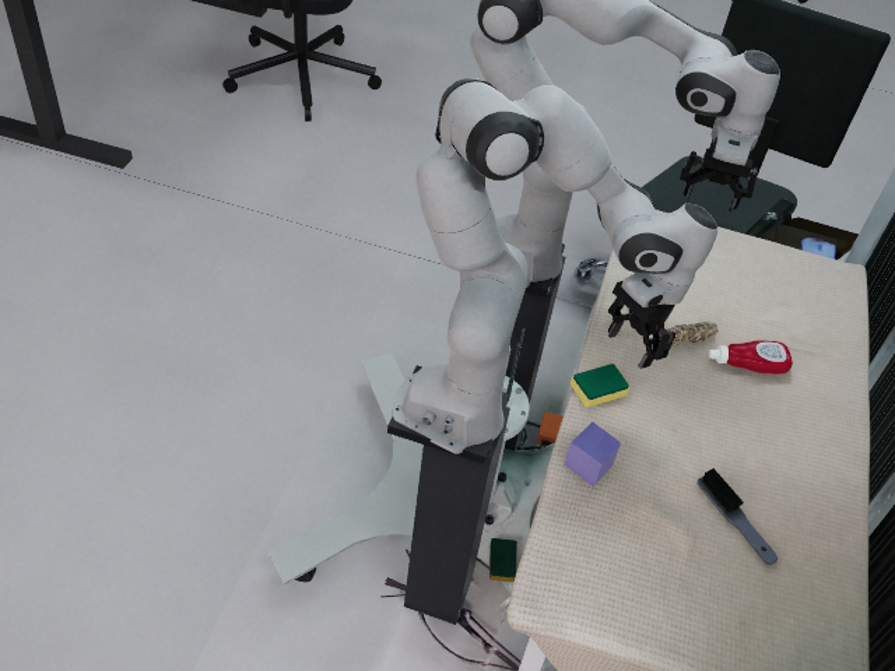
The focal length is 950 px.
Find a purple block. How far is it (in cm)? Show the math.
Location: (595, 455)
Opposite edges: (576, 473), (608, 432)
Apparent span = √((608 − 576)² + (473 − 432)²) = 52 px
Real span ≈ 10.2 cm
Depth = focal length × real span / apparent span = 950 × 10.2 / 52 = 186.3 cm
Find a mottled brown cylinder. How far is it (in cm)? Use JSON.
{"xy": [688, 334], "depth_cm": 209.7}
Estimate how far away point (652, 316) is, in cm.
172.8
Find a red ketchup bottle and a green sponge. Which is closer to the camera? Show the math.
Red ketchup bottle: at (775, 357), depth ≈ 206.4 cm
Green sponge: at (498, 572), depth ≈ 235.8 cm
Compare the depths: 206.4 < 235.8
Closer: red ketchup bottle
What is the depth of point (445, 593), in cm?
229.6
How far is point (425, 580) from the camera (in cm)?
228.3
